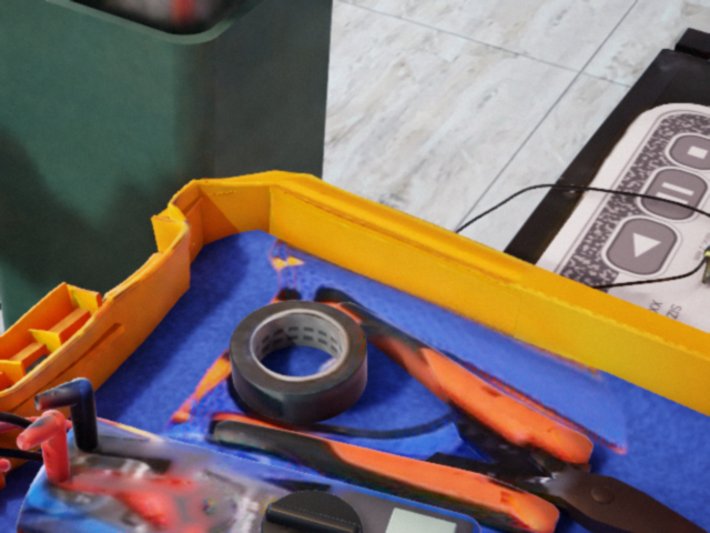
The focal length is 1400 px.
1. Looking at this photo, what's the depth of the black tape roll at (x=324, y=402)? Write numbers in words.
fifty-five centimetres
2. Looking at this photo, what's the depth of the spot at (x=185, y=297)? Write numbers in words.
sixty-one centimetres
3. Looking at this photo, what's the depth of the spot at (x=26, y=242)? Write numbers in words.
seventy-seven centimetres
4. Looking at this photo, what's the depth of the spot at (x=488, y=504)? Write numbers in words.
fifty-two centimetres
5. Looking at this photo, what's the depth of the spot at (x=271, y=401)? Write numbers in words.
fifty-five centimetres
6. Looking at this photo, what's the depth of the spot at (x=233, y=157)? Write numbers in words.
seventy centimetres
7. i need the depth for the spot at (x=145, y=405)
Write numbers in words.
fifty-five centimetres
